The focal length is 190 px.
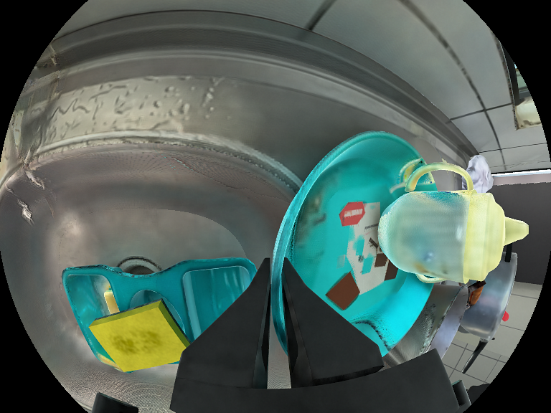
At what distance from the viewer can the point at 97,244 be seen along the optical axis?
0.586 ft

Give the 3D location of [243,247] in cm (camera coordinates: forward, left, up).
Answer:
(24.8, 4.2, -5.5)

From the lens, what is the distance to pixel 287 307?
90mm

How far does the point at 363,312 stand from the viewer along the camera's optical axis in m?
0.158

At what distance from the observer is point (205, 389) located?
0.087ft

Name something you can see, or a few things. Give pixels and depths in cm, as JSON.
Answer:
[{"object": "yellow baby sippy cup", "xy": [412, 244], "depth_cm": 11.4}]

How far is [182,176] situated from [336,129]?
168mm

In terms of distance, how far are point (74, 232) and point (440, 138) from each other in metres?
0.626

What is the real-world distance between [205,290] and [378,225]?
221 millimetres

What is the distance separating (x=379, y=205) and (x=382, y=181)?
0.023 metres

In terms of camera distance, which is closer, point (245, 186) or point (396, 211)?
point (396, 211)

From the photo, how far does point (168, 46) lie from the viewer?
0.107 m

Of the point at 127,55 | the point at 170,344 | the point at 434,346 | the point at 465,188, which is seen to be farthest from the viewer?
the point at 465,188

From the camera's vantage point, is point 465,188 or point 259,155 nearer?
point 259,155

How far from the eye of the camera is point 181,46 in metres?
0.111

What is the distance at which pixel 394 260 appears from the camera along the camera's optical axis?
136mm

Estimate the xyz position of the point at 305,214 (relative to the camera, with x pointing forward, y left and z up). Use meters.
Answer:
(0.135, -0.022, -0.006)

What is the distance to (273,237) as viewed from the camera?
23.8 centimetres
